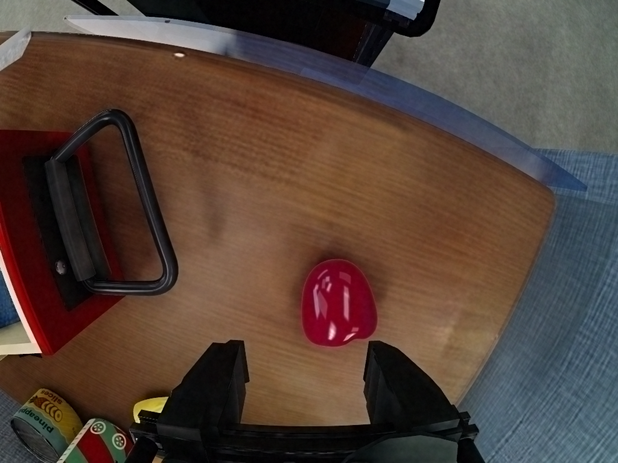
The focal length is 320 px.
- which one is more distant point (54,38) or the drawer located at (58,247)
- point (54,38)
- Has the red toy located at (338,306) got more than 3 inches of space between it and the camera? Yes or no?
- yes
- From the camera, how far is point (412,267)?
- 19.2 centimeters
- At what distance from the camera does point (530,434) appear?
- 18.6 centimeters
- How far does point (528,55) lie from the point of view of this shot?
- 74.6 centimeters
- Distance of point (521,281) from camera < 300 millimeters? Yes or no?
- yes
